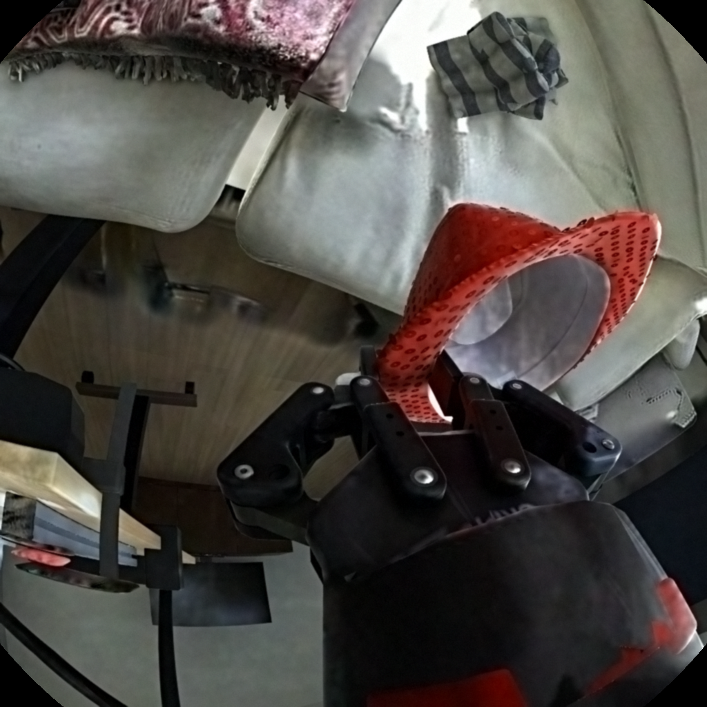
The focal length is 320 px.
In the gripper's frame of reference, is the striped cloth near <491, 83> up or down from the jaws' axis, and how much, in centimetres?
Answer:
up by 25.0
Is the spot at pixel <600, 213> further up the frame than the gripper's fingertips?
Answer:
yes
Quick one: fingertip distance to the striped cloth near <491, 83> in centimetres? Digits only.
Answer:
33.2
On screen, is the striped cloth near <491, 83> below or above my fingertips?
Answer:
above
